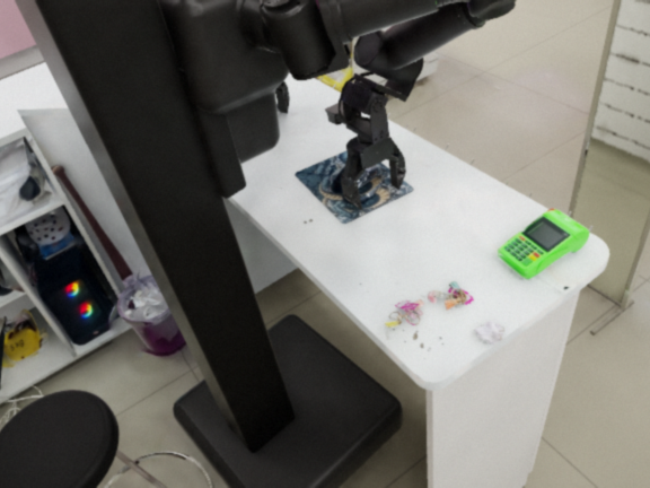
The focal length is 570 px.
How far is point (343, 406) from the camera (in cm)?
180.6
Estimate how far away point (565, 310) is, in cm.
117.2
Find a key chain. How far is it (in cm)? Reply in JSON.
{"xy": [454, 287], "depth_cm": 102.6}
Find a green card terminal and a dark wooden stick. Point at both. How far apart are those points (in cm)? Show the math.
Green card terminal: at (543, 243), depth ≈ 102.8 cm
Dark wooden stick: at (115, 255), depth ≈ 225.2 cm
Gap in the image plane ≈ 116.9 cm
Depth gap = 225.2 - 102.8 = 122.4 cm
Distance = sqrt(gap in the image plane^2 + depth gap^2) = sqrt(116.9^2 + 122.4^2) = 169.3 cm
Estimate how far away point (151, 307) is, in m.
2.27
